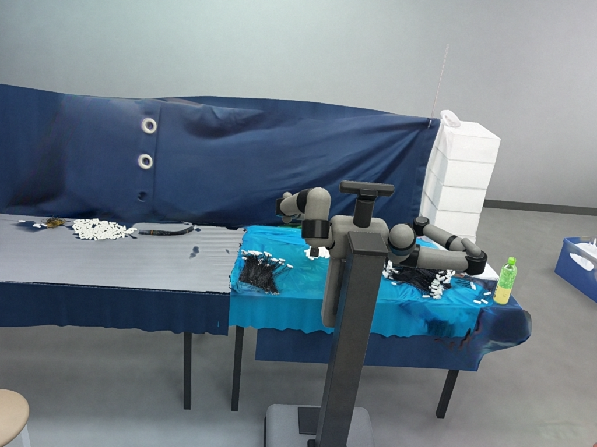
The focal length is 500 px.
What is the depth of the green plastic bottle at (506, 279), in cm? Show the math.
Physical size ≈ 19.2 cm
Edge pixels: (499, 303), (511, 263)
Size in the image = √((511 - 499)² + (303 - 263)²) = 42 px
Distance = focal length · physical size / size in the image = 500 · 19.2 / 42 = 228.6 cm
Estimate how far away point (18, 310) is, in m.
2.042
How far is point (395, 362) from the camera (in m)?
2.303
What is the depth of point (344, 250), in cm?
167.7
